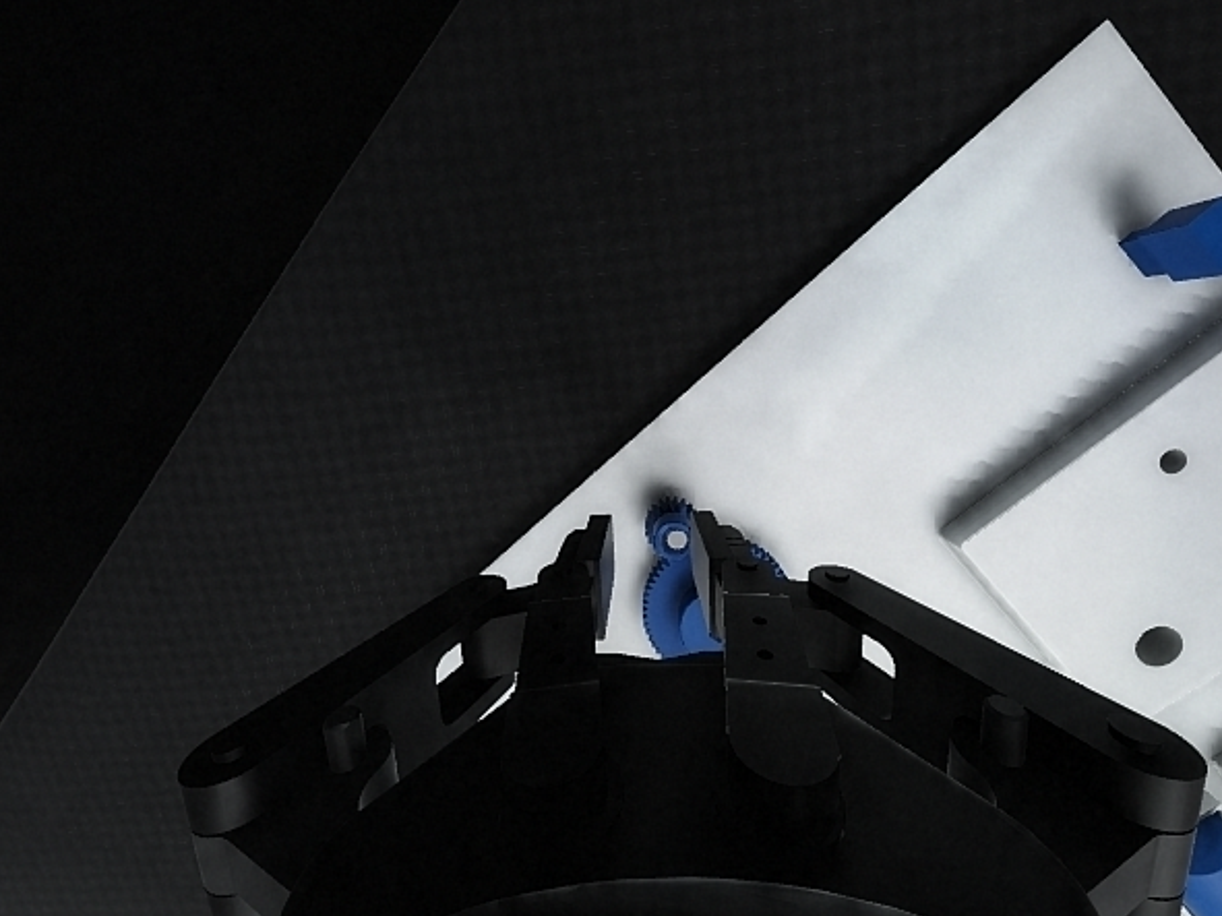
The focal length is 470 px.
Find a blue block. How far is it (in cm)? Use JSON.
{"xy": [1218, 249], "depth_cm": 14.8}
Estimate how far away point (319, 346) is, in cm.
20.0
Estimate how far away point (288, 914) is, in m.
0.05
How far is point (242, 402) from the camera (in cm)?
20.6
